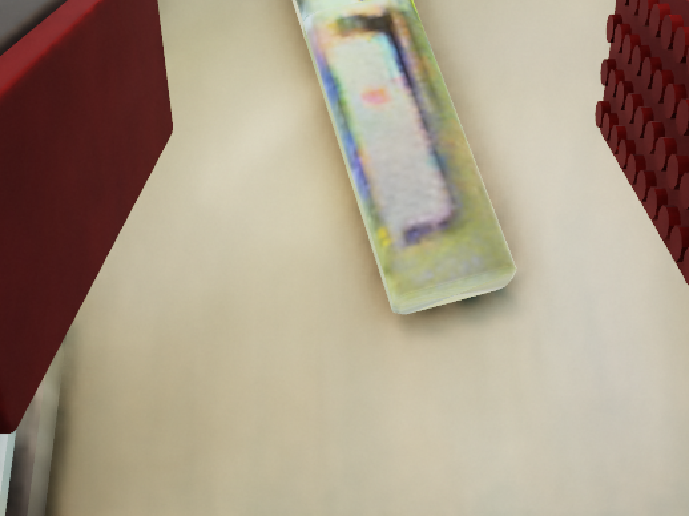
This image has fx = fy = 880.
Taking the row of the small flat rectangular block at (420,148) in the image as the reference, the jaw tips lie above it.
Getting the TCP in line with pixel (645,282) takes 0.056 metres to the right and 0.066 metres down.
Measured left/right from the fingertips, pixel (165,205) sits 0.045 metres to the left.
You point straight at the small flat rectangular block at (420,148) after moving 0.009 metres to the right and 0.042 metres down.
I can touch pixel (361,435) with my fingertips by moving 0.003 metres to the left, 0.085 metres down and 0.027 metres forward.
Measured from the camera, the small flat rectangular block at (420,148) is 0.182 metres away.
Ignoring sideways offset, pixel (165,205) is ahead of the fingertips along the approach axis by 0.065 metres.
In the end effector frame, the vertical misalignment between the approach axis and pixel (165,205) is 0.055 metres down.
